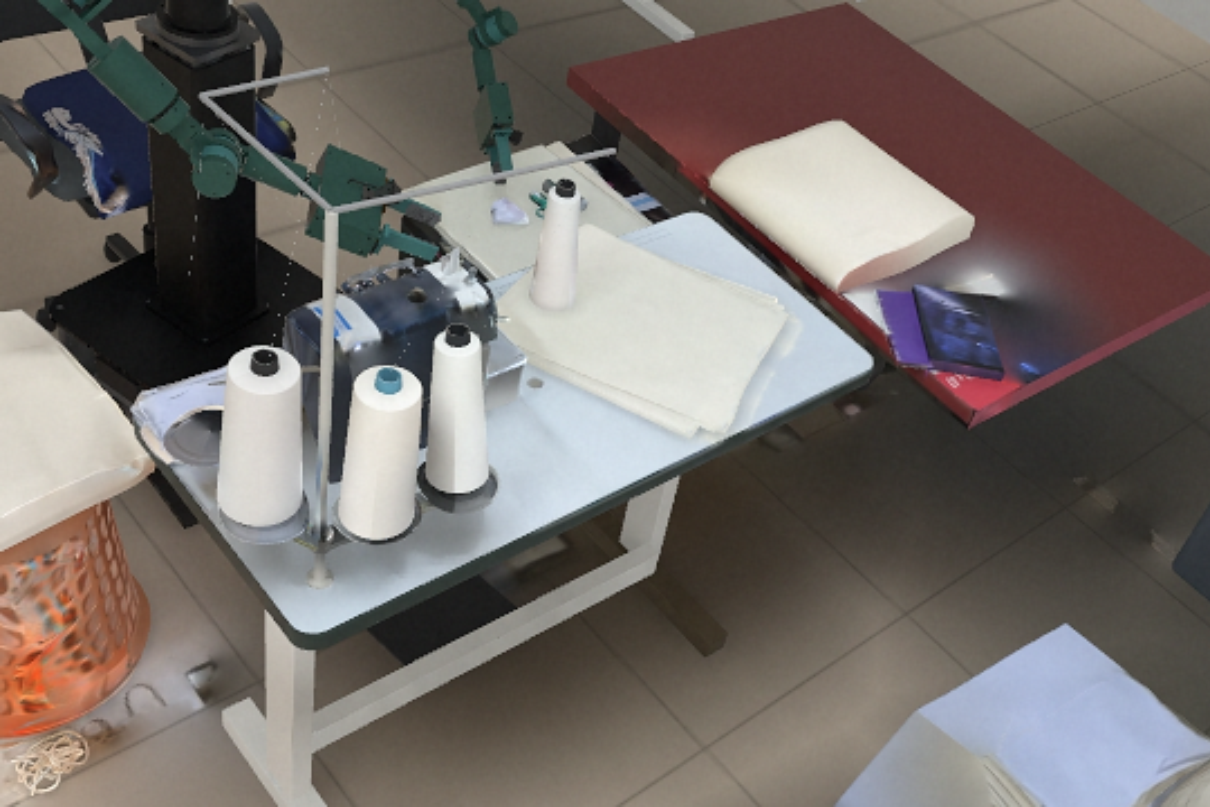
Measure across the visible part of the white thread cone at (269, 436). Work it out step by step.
Actual span ≈ 9.8 cm
Opposite edges: (222, 436), (302, 436)
Span in pixels = 302 - 222 = 80 px
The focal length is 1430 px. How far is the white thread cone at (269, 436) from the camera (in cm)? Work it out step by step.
Distance = focal length × actual span / span in pixels = 1430 × 9.8 / 80 = 175.2 cm
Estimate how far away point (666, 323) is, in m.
2.571
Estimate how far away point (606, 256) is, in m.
2.679
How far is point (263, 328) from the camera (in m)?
2.863
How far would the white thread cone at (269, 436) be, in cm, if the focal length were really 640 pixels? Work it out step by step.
Distance = focal length × actual span / span in pixels = 640 × 9.8 / 80 = 78.4 cm
